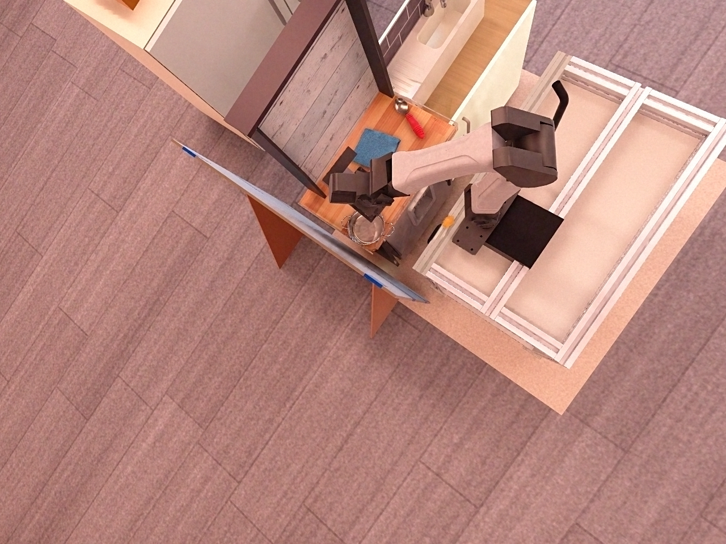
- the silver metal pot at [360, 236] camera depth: 1062 mm
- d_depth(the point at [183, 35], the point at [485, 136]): 554 mm
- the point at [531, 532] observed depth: 1329 mm
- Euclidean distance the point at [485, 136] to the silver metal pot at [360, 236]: 521 mm
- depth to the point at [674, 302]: 1311 mm
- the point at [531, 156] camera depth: 578 mm
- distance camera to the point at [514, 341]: 1416 mm
